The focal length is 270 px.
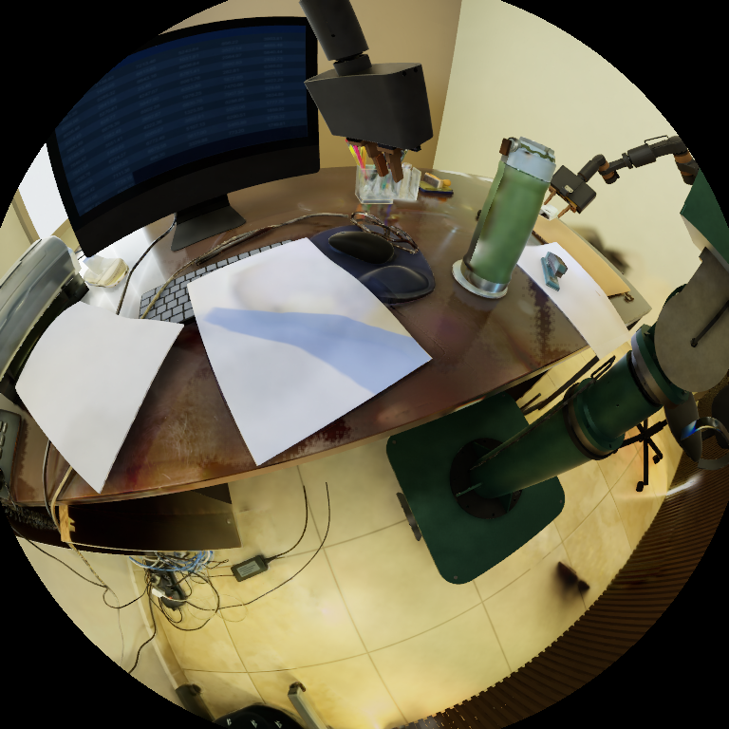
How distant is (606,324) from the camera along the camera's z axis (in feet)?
1.256

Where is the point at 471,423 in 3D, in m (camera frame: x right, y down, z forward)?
(0.335, 0.186, 0.782)

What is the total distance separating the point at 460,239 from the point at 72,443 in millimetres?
698

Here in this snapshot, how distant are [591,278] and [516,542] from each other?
2.414 ft

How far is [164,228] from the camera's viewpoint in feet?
1.573

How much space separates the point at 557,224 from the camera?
665 mm

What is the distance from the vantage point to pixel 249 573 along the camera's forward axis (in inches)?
25.14

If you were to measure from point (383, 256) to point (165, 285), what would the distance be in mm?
346

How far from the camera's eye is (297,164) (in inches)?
16.99

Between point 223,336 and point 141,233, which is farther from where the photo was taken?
point 141,233

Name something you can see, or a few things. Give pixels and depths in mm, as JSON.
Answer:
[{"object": "black desktop monitor", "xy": [201, 141], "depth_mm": 294}, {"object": "black computer mouse", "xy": [354, 242], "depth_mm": 375}, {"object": "green water bottle", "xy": [519, 200], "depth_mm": 248}, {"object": "black swivel chair", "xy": [649, 432], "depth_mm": 870}]

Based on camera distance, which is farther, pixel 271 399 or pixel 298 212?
pixel 298 212

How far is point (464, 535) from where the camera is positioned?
58.6 centimetres

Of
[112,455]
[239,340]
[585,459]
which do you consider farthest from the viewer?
[585,459]

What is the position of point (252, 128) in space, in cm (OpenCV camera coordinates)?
(-20.6, -43.5, 32.7)

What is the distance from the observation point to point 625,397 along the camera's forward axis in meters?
0.238

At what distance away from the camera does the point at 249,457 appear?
8.66 inches

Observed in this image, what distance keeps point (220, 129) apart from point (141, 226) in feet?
0.755
